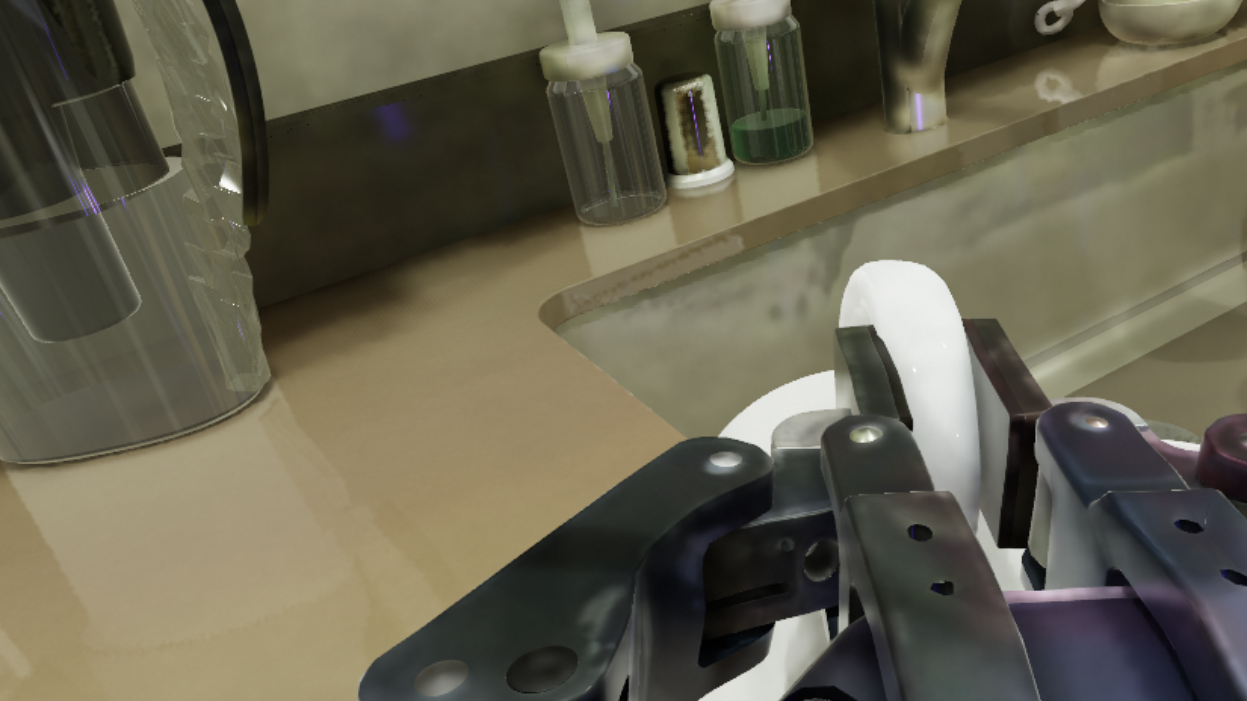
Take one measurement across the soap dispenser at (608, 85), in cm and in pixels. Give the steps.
Physical size ≈ 6.3 cm
Opposite edges: (547, 93), (643, 81)
Apparent size = √((643 − 547)² + (93 − 81)²) = 97 px
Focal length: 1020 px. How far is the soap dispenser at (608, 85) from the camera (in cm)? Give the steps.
Depth = focal length × physical size ÷ apparent size = 1020 × 6.3 ÷ 97 = 66.2 cm
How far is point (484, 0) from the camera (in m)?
0.681
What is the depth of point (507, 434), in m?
0.473
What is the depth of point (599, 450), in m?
0.447
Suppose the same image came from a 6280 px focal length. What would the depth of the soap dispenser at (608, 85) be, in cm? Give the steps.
Depth = focal length × physical size ÷ apparent size = 6280 × 6.3 ÷ 97 = 407.9 cm
